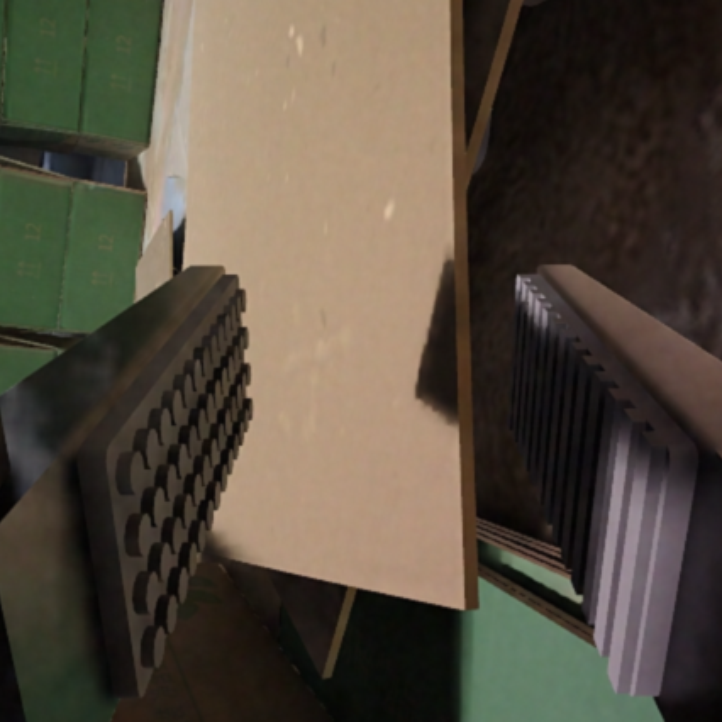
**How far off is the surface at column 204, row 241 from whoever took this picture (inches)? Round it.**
Estimated at 10 in.

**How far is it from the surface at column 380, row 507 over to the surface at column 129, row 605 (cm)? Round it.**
Close to 8 cm.

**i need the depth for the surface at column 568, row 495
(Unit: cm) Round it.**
Approximately 7 cm.

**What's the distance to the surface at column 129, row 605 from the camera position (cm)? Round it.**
Approximately 6 cm.

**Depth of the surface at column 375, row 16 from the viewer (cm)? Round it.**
Roughly 15 cm.

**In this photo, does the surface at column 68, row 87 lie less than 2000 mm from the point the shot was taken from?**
yes

